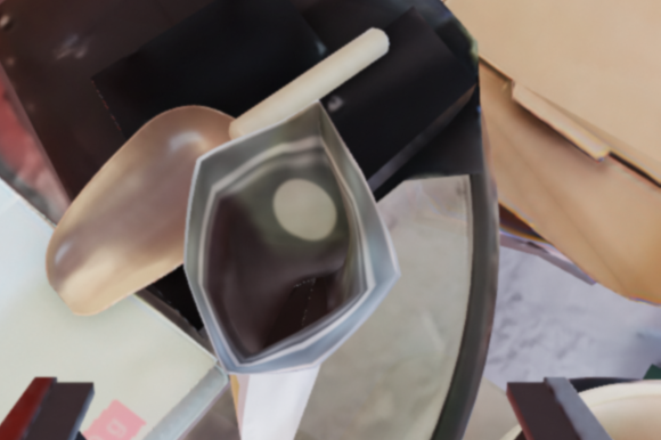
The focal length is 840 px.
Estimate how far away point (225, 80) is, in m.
0.415
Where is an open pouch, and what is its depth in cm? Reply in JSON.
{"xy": [255, 230], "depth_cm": 27.9}
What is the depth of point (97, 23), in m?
0.466
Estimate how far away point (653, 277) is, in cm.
59.0
